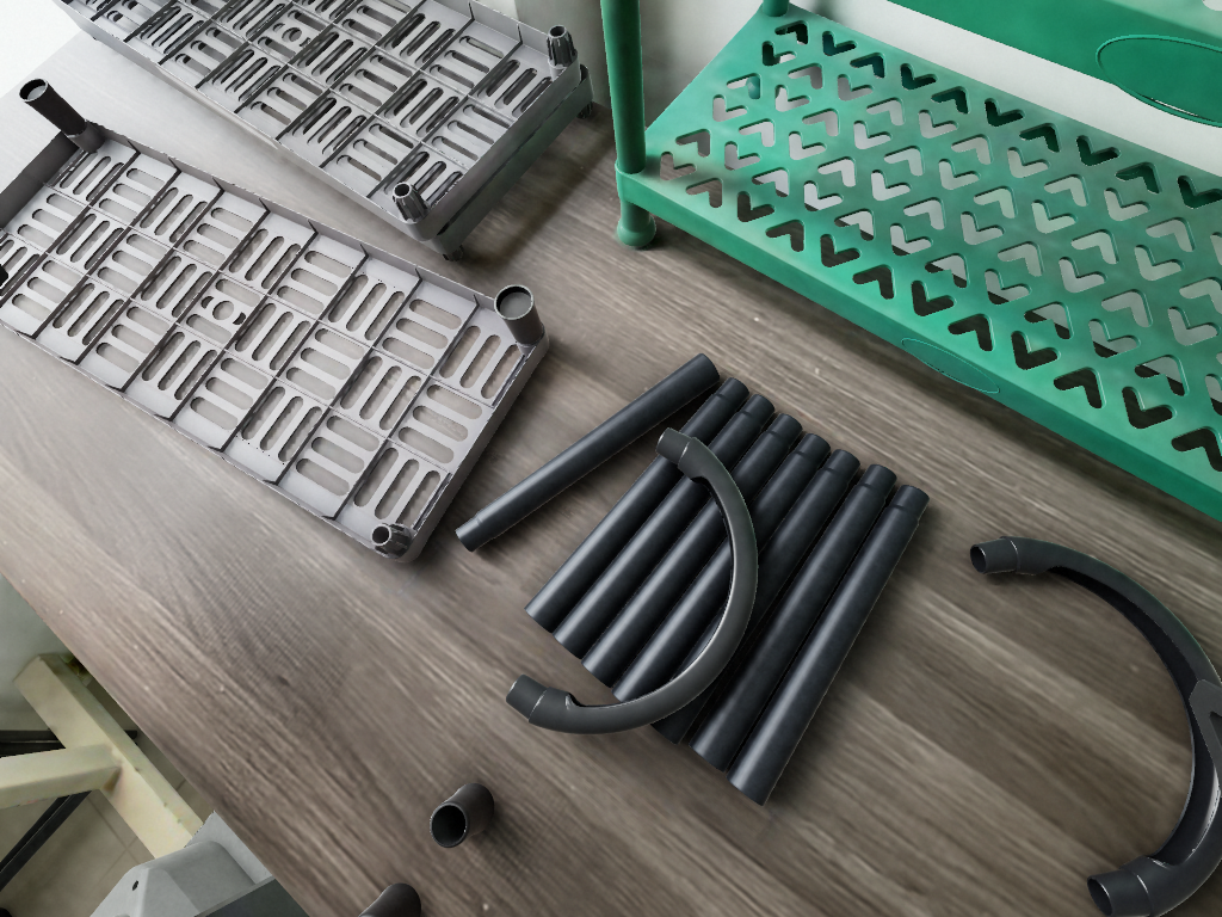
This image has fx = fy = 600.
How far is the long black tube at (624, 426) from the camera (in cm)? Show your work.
Real size ≈ 21.0 cm
Edge pixels: (461, 543), (713, 364)
Apparent size = √((713 − 461)² + (543 − 364)²) = 309 px
Distance = focal length × real size / apparent size = 600 × 21.0 / 309 = 40.8 cm
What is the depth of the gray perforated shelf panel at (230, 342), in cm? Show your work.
Real size ≈ 20.9 cm
Edge pixels: (176, 432), (307, 216)
Apparent size = √((307 − 176)² + (432 − 216)²) = 253 px
Distance = focal length × real size / apparent size = 600 × 20.9 / 253 = 49.6 cm
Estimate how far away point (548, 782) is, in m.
0.37
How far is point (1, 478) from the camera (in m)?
0.48
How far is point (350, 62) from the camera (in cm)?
53.5
